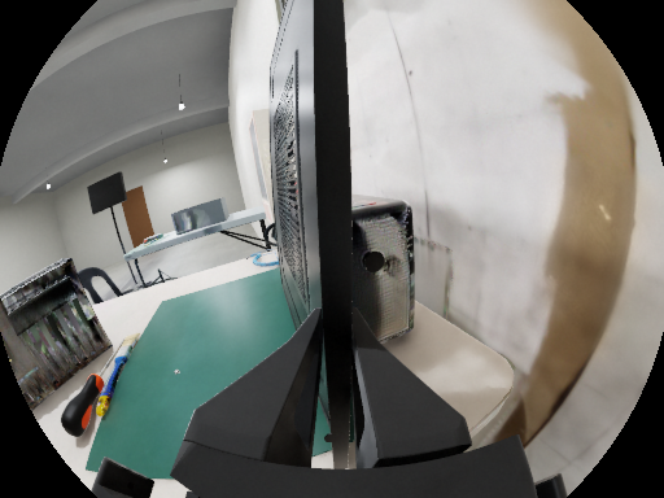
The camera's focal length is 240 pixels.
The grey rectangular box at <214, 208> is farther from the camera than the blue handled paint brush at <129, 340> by 49.8 inches.
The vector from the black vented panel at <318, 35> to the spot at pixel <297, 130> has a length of 3.2 inches.
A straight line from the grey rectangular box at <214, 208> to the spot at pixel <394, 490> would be 69.4 inches long.
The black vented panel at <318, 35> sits 1.8 inches from the camera.
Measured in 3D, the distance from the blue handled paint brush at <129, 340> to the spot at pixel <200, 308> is 5.9 inches.
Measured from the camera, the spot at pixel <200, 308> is 14.5 inches away.
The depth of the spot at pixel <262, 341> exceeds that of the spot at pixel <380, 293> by 2.4 inches.
